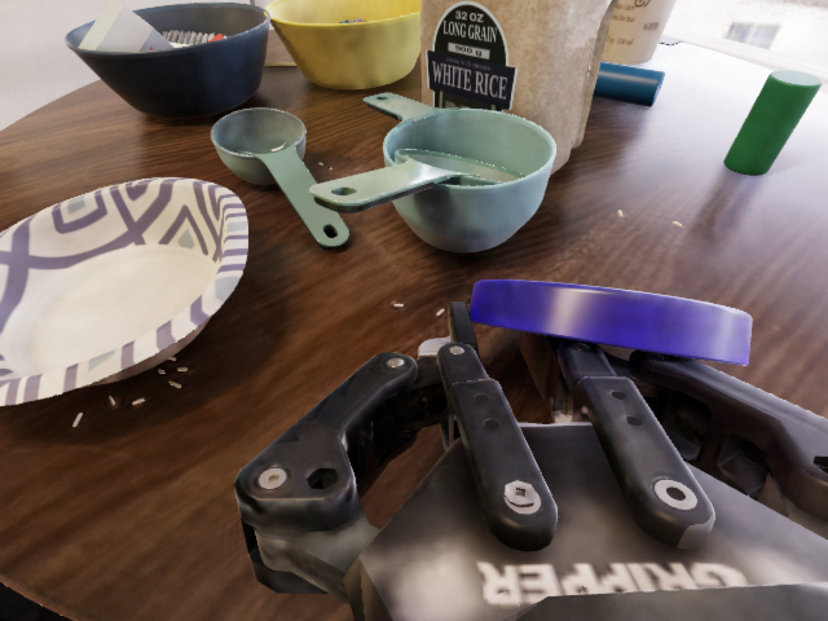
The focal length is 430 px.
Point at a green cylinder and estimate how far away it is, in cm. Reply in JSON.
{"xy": [775, 97], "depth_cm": 27.0}
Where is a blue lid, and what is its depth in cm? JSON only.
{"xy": [661, 335], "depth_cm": 11.4}
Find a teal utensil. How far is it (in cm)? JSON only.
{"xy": [239, 136], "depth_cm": 32.1}
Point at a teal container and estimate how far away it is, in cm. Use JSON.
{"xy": [520, 145], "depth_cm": 25.6}
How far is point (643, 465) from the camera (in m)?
0.077
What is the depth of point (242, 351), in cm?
20.7
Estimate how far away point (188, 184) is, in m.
0.241
